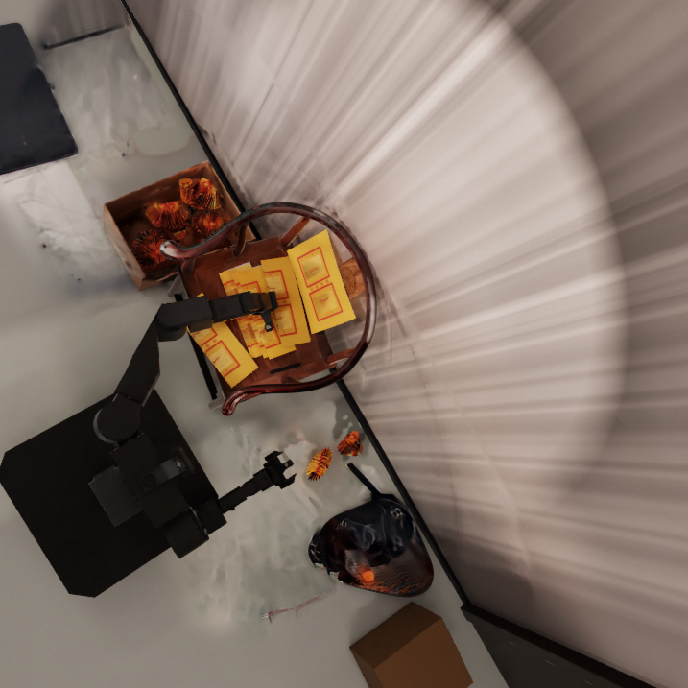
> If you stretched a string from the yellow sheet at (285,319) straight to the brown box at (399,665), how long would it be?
4.9 ft
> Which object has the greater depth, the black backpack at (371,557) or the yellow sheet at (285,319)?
the black backpack
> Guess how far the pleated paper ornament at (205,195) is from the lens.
8.0 ft
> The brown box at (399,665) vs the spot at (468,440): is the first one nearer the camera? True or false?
false
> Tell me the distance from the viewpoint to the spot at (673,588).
5.4 ft
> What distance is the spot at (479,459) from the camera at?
7.1 ft
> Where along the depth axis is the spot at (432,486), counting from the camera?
8.6 ft
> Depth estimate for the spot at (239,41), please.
6.8 ft
